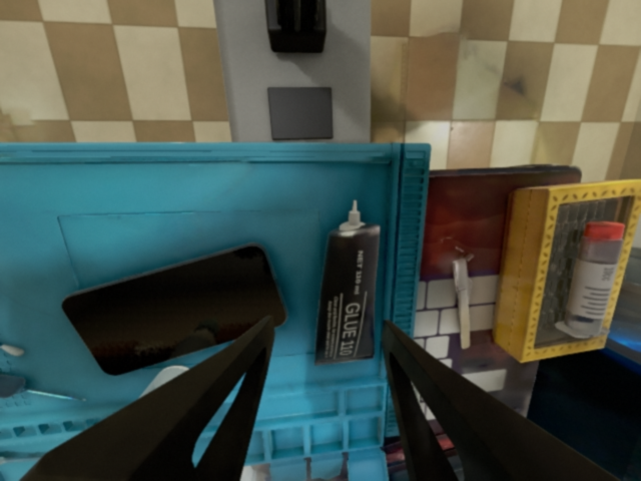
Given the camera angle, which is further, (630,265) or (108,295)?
(630,265)

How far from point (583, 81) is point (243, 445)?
165.0 centimetres

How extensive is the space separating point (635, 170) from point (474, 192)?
5.608 feet

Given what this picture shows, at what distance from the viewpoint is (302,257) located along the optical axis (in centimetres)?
17.6

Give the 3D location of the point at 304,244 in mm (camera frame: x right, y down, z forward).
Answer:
(-13, 3, 173)

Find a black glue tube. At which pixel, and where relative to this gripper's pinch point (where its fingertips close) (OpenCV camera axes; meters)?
(357,255), offset (0.021, -0.036, 0.030)

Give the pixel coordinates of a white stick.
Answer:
(461, 270)

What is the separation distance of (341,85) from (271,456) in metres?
0.847

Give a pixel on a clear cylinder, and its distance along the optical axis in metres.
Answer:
(597,279), 0.152 metres

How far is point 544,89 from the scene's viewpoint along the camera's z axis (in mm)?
903

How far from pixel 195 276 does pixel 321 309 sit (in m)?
0.101

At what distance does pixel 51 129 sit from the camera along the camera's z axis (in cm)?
75.8

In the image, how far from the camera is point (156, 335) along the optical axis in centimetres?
16.8

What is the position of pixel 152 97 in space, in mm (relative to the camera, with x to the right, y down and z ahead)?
(-624, -531, 767)

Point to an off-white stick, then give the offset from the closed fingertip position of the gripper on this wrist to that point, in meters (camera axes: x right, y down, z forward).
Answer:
(463, 331), offset (0.140, 0.046, 0.100)

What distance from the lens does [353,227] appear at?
145 mm

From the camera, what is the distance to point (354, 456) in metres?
0.218

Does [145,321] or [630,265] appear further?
[630,265]

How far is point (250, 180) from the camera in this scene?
157 mm

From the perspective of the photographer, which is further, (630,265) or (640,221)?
(640,221)

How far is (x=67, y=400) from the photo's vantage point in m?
0.182
